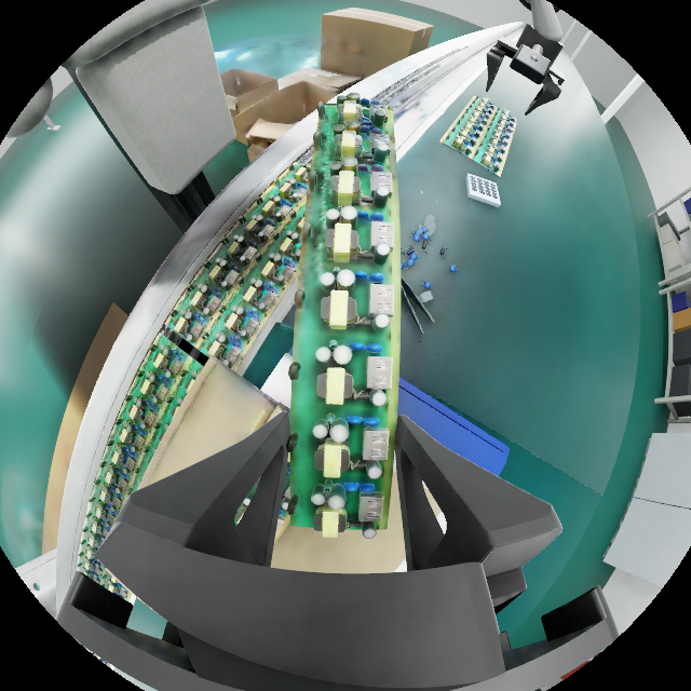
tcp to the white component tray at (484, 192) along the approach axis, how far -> 24.1 centimeters
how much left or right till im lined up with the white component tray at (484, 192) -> Right by 17.0 centimeters
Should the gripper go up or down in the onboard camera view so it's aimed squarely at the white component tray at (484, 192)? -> Up
